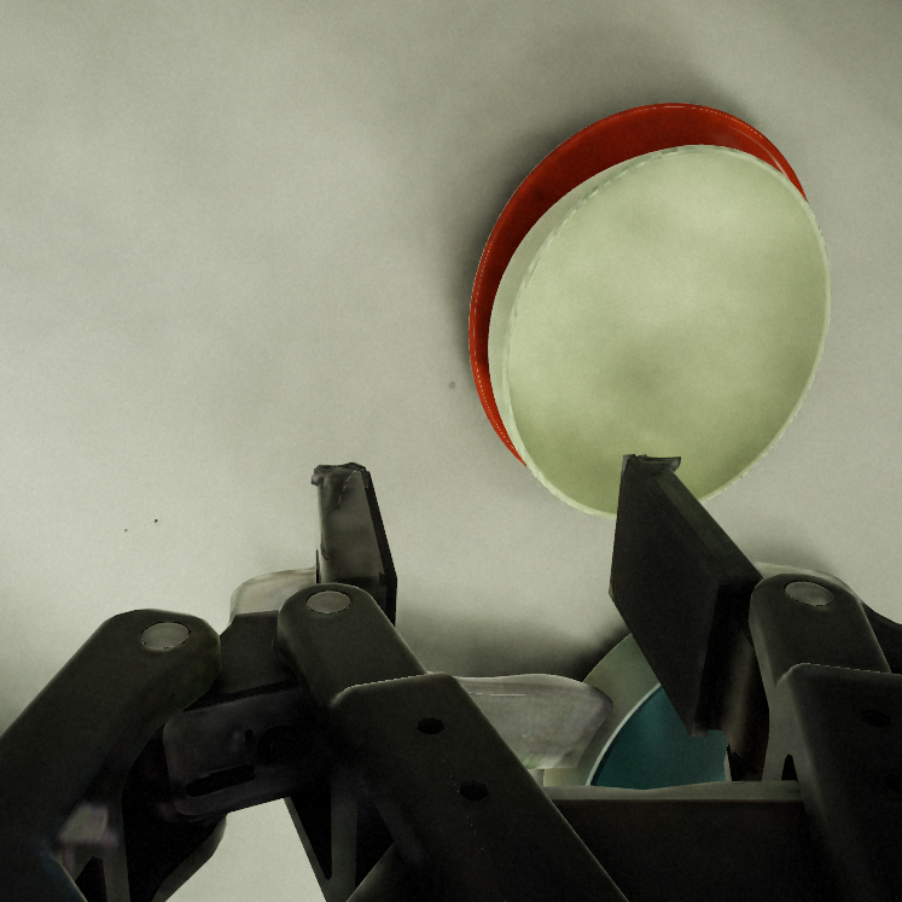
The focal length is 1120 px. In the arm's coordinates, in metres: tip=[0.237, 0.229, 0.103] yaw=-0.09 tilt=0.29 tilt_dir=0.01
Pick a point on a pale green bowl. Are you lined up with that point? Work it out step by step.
Pale green bowl: at (641, 297)
Going straight down, the gripper lands at: (295, 358)
Error right in the picture ≈ 0.087 m
Error up in the picture ≈ 0.009 m
Picture right, in the arm's axes = (cos(yaw), sin(yaw)) = (cos(-0.09), sin(-0.09)) = (0.996, -0.090)
Picture up, in the arm's axes = (-sin(yaw), cos(yaw)) = (0.090, 0.996)
Move = error right × picture right + error up × picture up = 0.087 × (0.996, -0.090) + 0.009 × (0.090, 0.996) = (0.087, 0.001) m
Target = tip + move = (0.237, 0.229) + (0.087, 0.001) = (0.324, 0.230) m
Distance to move = √(0.087² + 0.001²) = 0.087 m
Lined up (within 0.02 m)? 0.087 ≥ 0.02, so no
